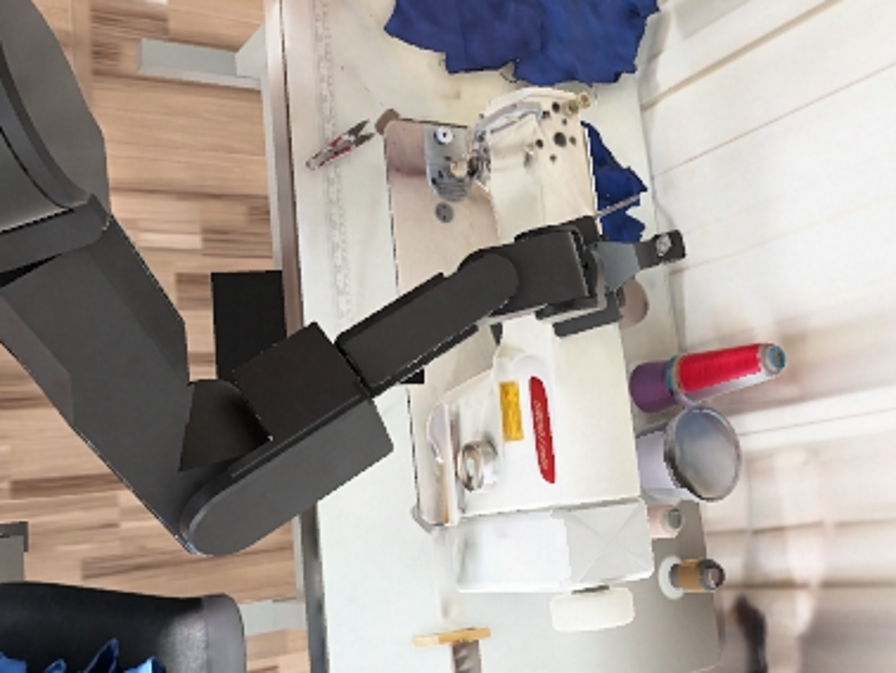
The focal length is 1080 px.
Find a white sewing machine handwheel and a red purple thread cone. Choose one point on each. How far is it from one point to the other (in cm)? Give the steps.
White sewing machine handwheel: pixel (605, 600), depth ≈ 105.0 cm
Red purple thread cone: pixel (641, 387), depth ≈ 138.8 cm
Gap in the image plane ≈ 18.7 cm
Depth gap = 138.8 − 105.0 = 33.8 cm
Straight-line distance = √(gap in the image plane² + depth gap²) = √(18.7² + 33.8²) = 38.6 cm
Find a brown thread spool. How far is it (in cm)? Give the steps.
Pixel: (688, 569)
Edge pixels: (669, 575), (725, 575)
Span in the image = 725 − 669 = 56 px
True span ≈ 7.2 cm
Depth = focal length × true span / span in the image = 1080 × 7.2 / 56 = 138.9 cm
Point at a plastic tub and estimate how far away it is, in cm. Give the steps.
Pixel: (676, 468)
Edge pixels: (688, 407), (688, 500)
Span in the image = 500 − 407 = 93 px
True span ≈ 11.1 cm
Depth = focal length × true span / span in the image = 1080 × 11.1 / 93 = 128.9 cm
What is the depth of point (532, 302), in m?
0.883
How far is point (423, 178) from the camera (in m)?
1.300
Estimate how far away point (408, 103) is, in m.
1.313
